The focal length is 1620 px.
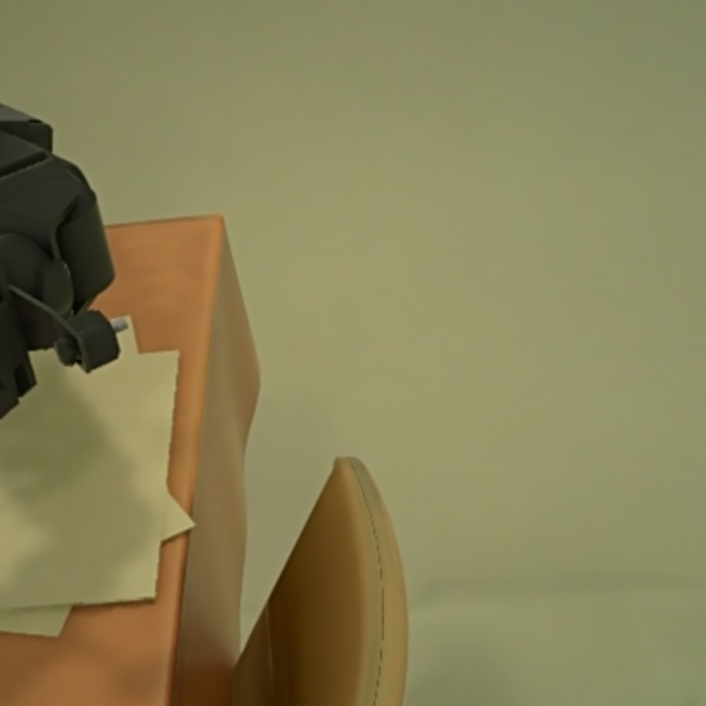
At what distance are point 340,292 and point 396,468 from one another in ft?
1.57

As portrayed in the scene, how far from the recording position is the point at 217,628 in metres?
1.17

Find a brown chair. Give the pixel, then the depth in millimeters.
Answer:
(333, 672), 961 millimeters

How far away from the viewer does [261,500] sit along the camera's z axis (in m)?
2.30

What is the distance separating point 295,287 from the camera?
108.23 inches

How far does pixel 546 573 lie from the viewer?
213.0 centimetres

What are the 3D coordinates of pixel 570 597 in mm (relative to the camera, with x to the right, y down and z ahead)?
(272, 309, 2091)

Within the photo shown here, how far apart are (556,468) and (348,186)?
0.90 meters

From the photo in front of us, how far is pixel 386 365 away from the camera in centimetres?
253.8

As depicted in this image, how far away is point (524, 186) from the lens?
116.02 inches

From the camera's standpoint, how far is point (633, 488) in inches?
88.62

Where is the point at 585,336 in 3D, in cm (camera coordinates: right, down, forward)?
(35.7, -2.6, 255.1)

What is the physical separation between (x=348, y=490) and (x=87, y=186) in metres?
0.26

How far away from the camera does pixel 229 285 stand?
1.45m
